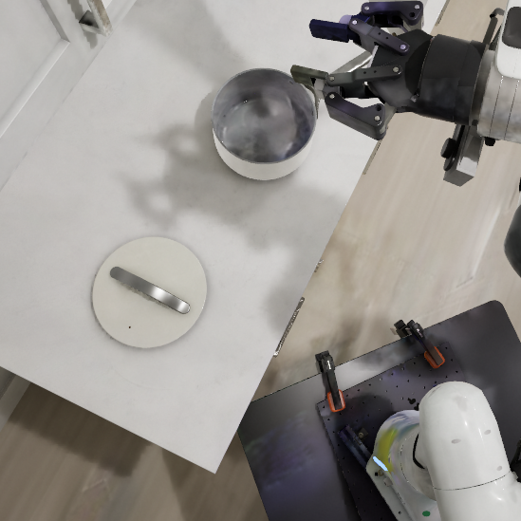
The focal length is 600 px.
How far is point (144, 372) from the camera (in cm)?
108.4
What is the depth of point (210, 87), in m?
1.264
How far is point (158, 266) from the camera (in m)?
1.127
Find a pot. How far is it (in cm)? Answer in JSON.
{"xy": [252, 100], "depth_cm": 126.0}
